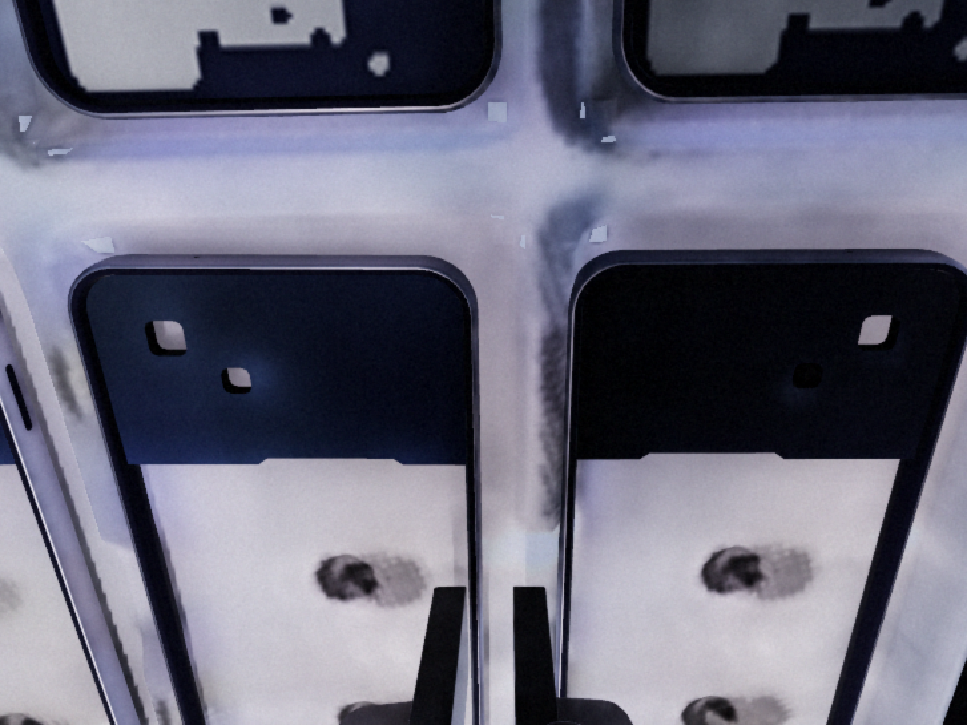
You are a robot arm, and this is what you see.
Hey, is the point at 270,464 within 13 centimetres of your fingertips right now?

yep

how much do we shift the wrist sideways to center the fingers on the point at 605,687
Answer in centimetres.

2.9 centimetres to the right

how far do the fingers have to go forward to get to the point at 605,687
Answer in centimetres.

2.3 centimetres

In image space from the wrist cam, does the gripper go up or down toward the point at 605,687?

down

